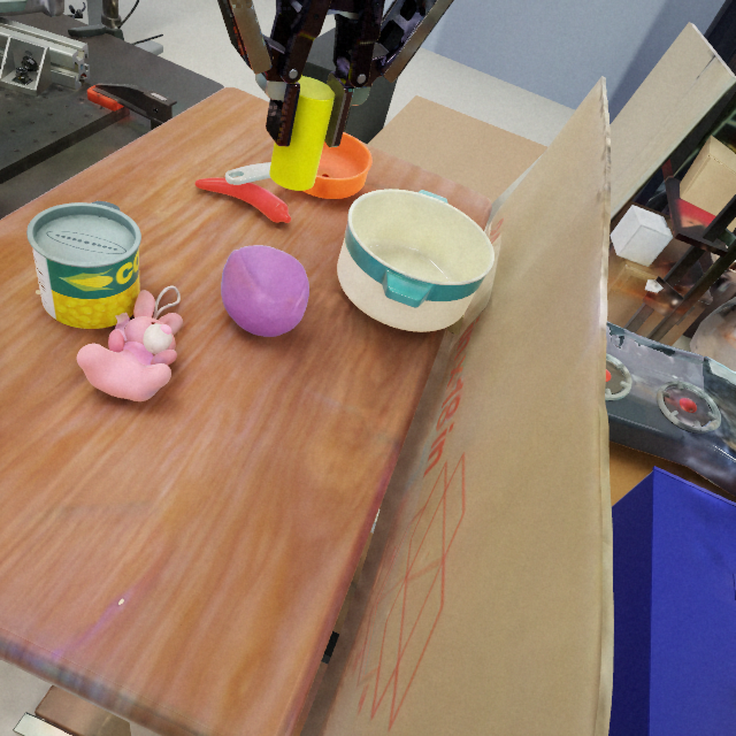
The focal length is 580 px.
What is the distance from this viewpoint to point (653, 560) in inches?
17.82

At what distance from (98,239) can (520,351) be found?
0.28 m

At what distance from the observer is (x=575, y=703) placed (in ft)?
0.52

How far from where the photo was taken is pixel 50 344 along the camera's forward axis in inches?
14.80

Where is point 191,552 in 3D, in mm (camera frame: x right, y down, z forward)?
(-95, 99, 311)

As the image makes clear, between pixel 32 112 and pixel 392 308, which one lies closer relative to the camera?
pixel 392 308

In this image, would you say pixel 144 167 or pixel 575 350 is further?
pixel 144 167

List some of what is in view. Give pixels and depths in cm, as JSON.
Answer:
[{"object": "cream pot", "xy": [391, 254], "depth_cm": 54.0}, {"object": "pink plush toy", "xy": [124, 372], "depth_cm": 34.6}, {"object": "yellow block", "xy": [319, 97], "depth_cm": 32.8}, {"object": "tin can", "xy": [102, 292], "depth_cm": 37.3}, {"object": "red toy chili", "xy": [266, 199], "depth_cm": 51.9}, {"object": "purple rounded toy", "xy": [273, 292], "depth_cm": 39.2}]

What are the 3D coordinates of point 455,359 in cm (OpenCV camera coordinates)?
(7.4, -0.7, 48.5)

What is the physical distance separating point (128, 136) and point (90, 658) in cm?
56.1

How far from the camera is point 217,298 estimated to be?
1.460 ft

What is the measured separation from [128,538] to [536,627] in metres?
0.21

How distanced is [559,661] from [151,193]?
48.2 cm

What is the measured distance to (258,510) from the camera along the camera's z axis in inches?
13.29

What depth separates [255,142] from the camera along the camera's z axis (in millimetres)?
618

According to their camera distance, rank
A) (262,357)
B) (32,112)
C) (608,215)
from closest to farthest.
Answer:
(608,215) → (262,357) → (32,112)

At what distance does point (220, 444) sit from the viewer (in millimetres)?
360

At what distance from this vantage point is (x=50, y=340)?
1.239ft
